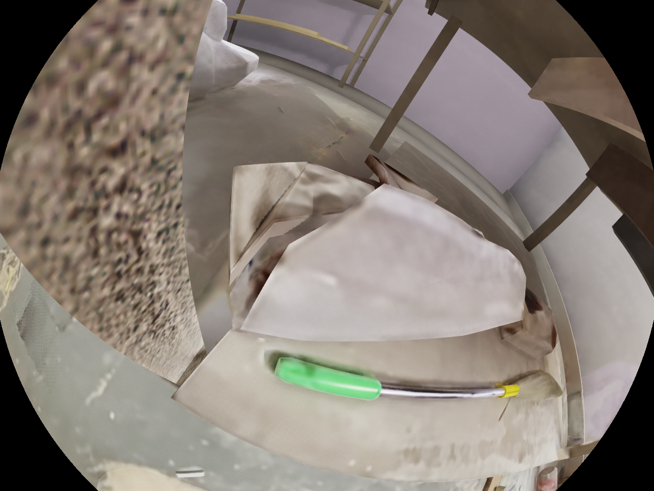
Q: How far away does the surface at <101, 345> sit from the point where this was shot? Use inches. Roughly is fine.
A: Approx. 8in.
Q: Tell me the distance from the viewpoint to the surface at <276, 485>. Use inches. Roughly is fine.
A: Approx. 7in.
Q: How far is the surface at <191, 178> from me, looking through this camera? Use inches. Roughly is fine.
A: Approx. 18in.
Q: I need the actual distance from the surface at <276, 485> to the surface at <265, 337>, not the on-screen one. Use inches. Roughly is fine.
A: Approx. 10in.
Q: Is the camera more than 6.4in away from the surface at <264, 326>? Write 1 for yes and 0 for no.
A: 0
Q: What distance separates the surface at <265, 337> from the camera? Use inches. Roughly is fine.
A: Approx. 6in.
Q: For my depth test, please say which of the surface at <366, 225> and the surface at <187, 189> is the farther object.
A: The surface at <187, 189>.
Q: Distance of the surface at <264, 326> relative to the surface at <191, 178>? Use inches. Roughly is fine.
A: Approx. 19in.
